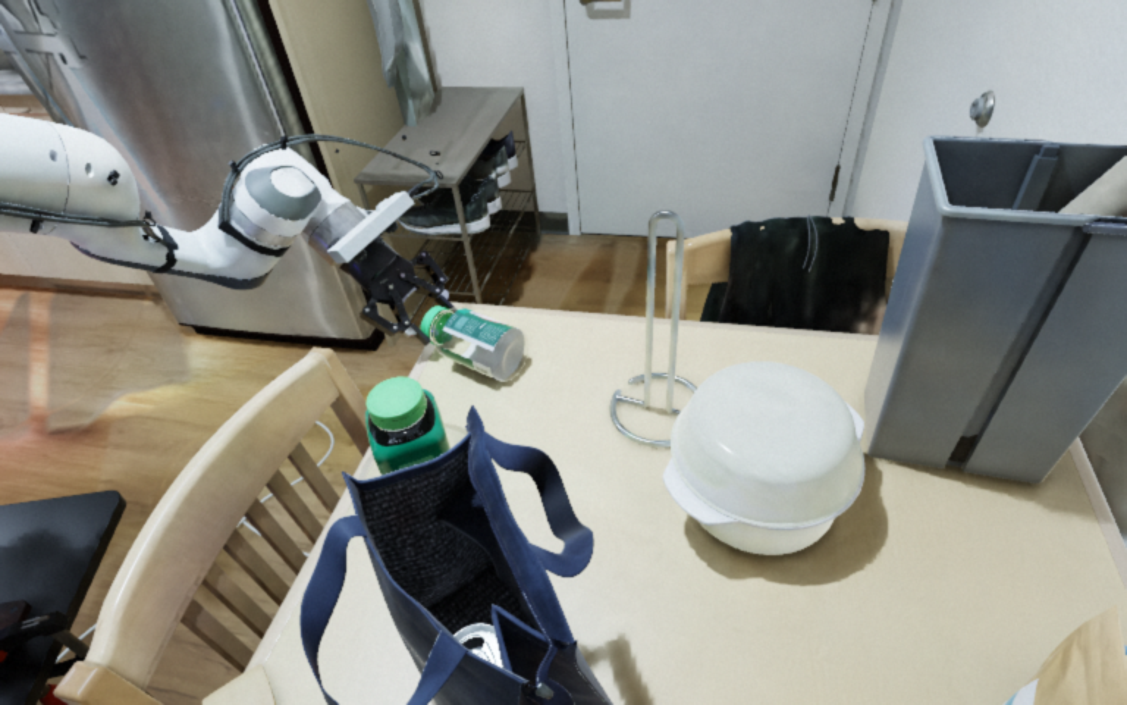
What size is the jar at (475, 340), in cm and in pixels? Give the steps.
Real size ≈ 15.2 cm
Opposite edges: (431, 323), (525, 361)
Apparent size = sqrt((525 - 431)^2 + (361 - 323)^2) = 101 px
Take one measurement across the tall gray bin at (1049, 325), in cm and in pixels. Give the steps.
Real size ≈ 37.2 cm
Opposite edges: (981, 474), (1033, 139)
Apparent size = sqrt((1033 - 981)^2 + (474 - 139)^2) = 339 px
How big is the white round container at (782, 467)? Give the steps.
Real size ≈ 19.2 cm
Opposite edges: (670, 444), (859, 444)
Apparent size = 859 - 670 = 189 px
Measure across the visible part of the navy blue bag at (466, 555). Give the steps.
Real size ≈ 20.1 cm
Opposite edges: (319, 555), (592, 555)
Apparent size = 592 - 319 = 273 px
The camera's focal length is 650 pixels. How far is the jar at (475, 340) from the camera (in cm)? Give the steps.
Depth = focal length * real size / apparent size = 650 * 15.2 / 101 = 97.8 cm
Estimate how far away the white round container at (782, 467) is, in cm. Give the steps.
Depth = focal length * real size / apparent size = 650 * 19.2 / 189 = 66.0 cm
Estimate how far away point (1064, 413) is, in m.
0.678
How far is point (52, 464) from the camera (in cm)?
197.2
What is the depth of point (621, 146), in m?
2.397
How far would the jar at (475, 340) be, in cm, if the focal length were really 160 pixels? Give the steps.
Depth = focal length * real size / apparent size = 160 * 15.2 / 101 = 24.1 cm
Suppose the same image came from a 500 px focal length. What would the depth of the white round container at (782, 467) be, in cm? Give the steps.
Depth = focal length * real size / apparent size = 500 * 19.2 / 189 = 50.8 cm
